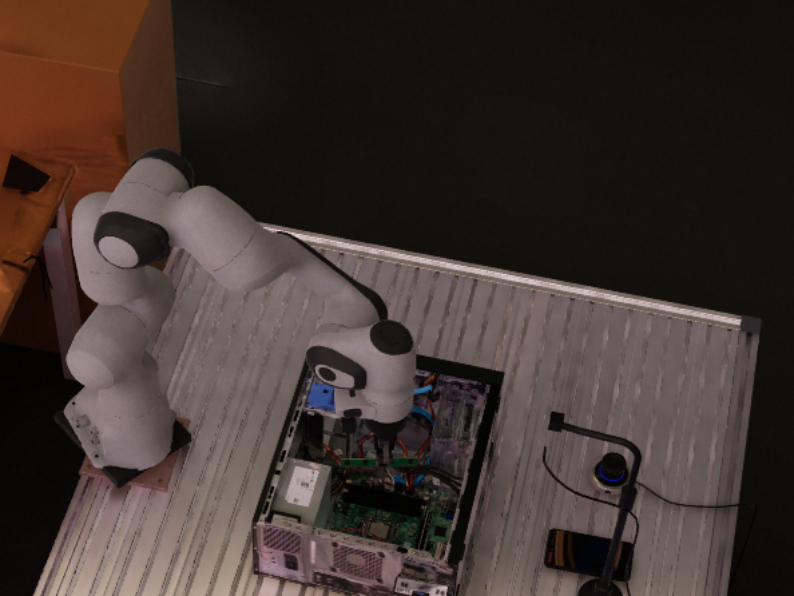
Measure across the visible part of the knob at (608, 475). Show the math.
Real size ≈ 7.6 cm
Opposite edges: (596, 488), (625, 460)
Size in pixels = √((625 − 596)² + (488 − 460)²) = 40 px
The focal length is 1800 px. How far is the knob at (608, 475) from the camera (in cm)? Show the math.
Depth = focal length × real size ÷ size in pixels = 1800 × 7.6 ÷ 40 = 342.0 cm
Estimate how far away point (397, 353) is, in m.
2.871
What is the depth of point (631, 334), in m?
3.620
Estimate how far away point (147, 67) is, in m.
3.906
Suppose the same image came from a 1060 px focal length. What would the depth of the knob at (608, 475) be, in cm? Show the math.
Depth = focal length × real size ÷ size in pixels = 1060 × 7.6 ÷ 40 = 201.4 cm
